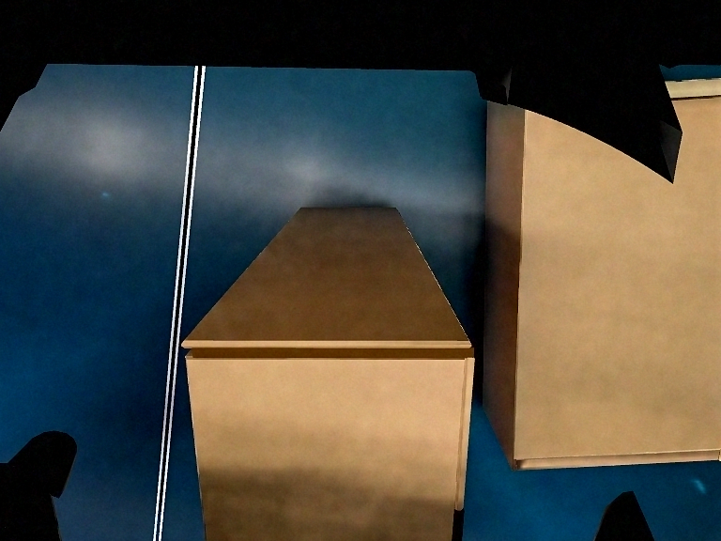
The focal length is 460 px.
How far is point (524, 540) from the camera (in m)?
0.332
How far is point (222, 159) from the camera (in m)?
0.258
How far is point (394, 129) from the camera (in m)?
0.254
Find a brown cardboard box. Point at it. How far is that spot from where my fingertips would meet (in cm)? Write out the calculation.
Where the fingertips would meet: pixel (342, 475), depth ≈ 13.0 cm
Brown cardboard box: pixel (343, 367), depth ≈ 8.9 cm
Forward = object depth − fingertip depth = 8.9 − 13.0 = -4.1 cm
Right of the fingertips ≈ 0.2 cm
Down from the fingertips ≈ -3.9 cm
Straight-line distance = √(forward² + right² + down²) = √((-4.1)² + 0.2² + (-3.9)²) = 5.7 cm
